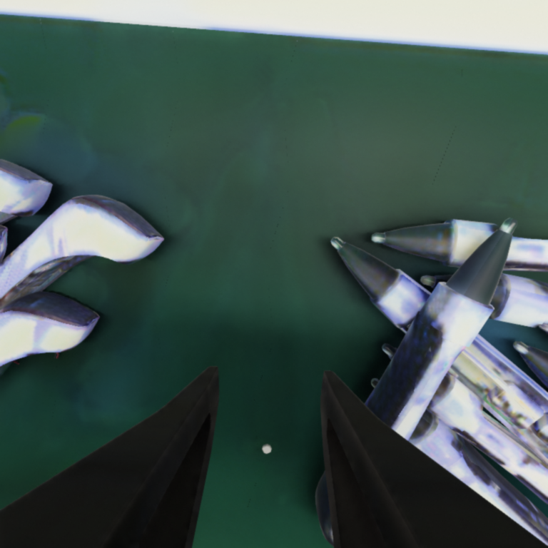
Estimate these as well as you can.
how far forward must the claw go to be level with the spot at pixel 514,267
44 millimetres

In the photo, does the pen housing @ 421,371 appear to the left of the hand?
No

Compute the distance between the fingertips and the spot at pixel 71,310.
118 millimetres

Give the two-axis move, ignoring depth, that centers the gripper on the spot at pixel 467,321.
Right by 76 millimetres, up by 10 millimetres

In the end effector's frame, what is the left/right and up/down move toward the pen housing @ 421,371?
Right by 61 millimetres, down by 12 millimetres

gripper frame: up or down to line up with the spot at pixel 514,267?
Up

